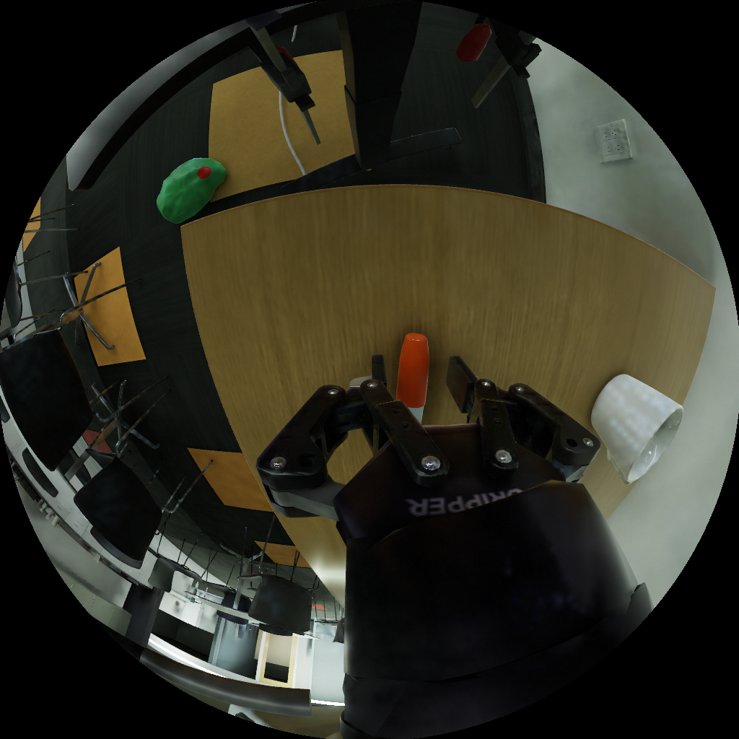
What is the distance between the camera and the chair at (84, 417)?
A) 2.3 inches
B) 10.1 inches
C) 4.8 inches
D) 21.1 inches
D) 21.1 inches
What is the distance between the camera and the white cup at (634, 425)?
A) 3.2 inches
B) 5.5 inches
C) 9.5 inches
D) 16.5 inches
B) 5.5 inches
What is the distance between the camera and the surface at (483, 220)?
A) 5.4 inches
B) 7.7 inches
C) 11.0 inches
A) 5.4 inches
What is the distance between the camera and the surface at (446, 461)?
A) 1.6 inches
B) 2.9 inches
B) 2.9 inches
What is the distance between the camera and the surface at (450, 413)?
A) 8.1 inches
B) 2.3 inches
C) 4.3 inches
A) 8.1 inches
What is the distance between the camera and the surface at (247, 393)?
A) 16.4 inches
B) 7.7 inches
B) 7.7 inches
